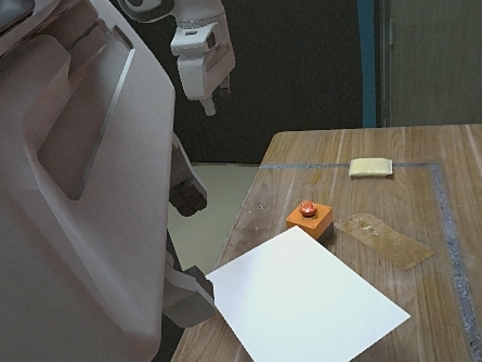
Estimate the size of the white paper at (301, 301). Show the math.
Real span ~ 21.4 cm
Edge pixels: (241, 343), (349, 268)
Span in pixels = sqrt((349 - 241)**2 + (343 - 268)**2) = 131 px
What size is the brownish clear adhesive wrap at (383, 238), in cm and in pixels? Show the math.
Real span ~ 18.8 cm
Edge pixels: (346, 217), (421, 261)
Span in pixels = sqrt((421 - 346)**2 + (261 - 217)**2) = 87 px
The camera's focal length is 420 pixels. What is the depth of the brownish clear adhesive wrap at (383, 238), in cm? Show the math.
Distance from the camera = focal length * real span / span in pixels = 420 * 18.8 / 87 = 90.8 cm
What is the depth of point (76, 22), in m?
0.136
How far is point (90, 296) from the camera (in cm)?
8.8
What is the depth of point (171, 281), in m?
0.147
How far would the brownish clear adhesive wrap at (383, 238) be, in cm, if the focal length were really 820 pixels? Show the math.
Distance from the camera = focal length * real span / span in pixels = 820 * 18.8 / 87 = 177.2 cm
